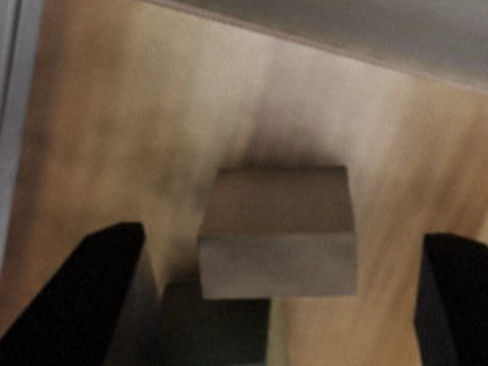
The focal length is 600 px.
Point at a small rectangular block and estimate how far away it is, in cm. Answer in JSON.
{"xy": [249, 208], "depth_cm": 11.8}
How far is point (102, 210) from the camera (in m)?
0.140
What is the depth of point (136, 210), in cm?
14.0
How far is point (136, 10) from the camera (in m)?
0.125
